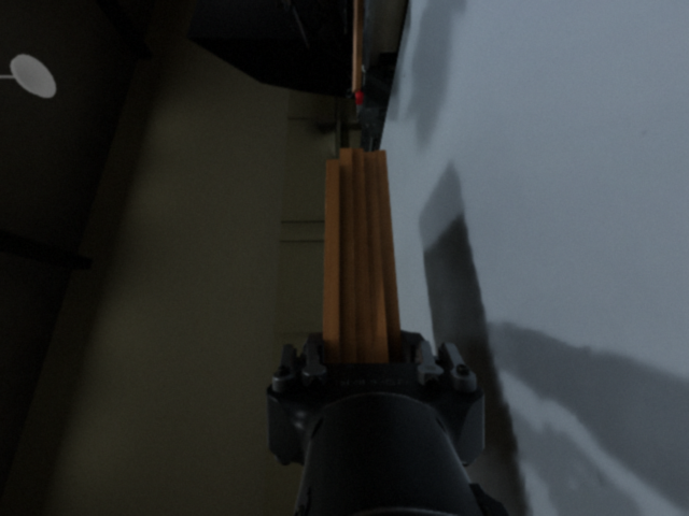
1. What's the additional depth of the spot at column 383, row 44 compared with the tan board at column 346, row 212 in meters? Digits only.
0.305
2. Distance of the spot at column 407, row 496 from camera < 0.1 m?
yep
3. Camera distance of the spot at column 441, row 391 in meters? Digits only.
0.107
